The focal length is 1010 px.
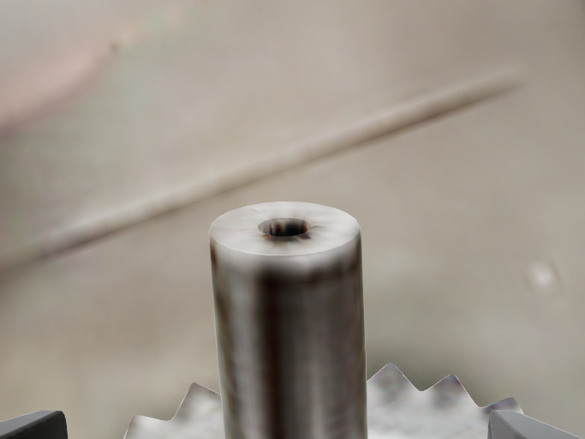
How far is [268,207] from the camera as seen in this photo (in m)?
0.111

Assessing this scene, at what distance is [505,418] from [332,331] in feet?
0.063

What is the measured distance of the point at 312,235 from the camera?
0.339 feet

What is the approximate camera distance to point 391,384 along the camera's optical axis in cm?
18.1

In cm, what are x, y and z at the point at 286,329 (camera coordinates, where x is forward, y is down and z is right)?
(10.2, 1.1, -0.1)

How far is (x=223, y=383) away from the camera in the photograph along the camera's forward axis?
10.9 cm

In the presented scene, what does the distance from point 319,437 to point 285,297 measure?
0.017 metres

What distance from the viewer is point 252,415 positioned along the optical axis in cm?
10.6

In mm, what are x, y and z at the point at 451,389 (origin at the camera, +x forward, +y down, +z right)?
(180, 30, 29)

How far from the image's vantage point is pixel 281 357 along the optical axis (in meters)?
0.103

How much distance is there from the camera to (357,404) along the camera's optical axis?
109 mm

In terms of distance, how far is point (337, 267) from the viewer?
0.101 meters

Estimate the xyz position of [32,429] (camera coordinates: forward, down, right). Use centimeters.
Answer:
(9.9, 2.0, -2.5)

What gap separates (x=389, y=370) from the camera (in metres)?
0.185

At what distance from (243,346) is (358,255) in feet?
0.049
